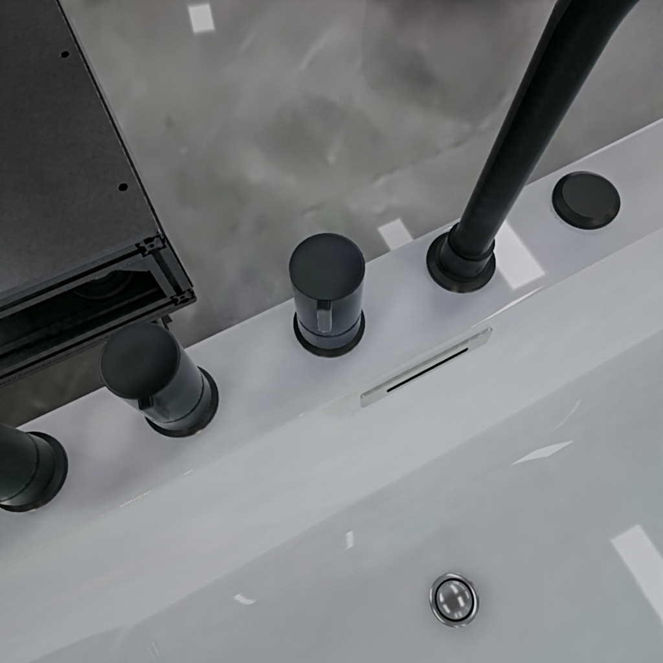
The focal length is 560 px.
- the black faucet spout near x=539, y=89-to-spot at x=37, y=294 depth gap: 34.2cm
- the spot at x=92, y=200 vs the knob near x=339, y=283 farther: The spot at x=92, y=200
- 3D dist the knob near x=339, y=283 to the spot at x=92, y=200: 38.5cm
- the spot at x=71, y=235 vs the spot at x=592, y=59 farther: The spot at x=71, y=235
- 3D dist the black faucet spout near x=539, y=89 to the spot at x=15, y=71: 62.6cm
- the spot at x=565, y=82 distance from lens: 21.3cm
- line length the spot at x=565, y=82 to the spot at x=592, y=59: 1.2cm
